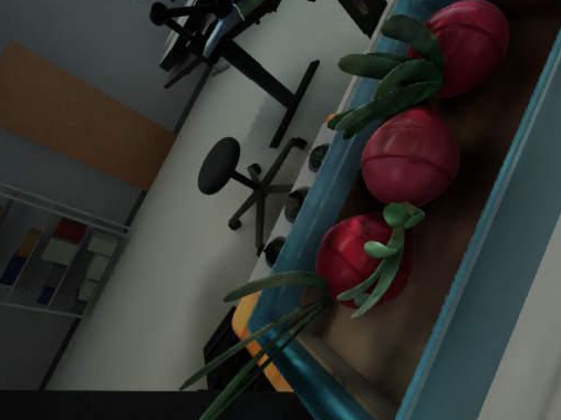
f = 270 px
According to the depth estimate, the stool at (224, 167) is 1146 mm from the camera.
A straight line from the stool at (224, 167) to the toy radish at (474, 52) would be 1057 mm long.
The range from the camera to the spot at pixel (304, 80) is 1718 mm.
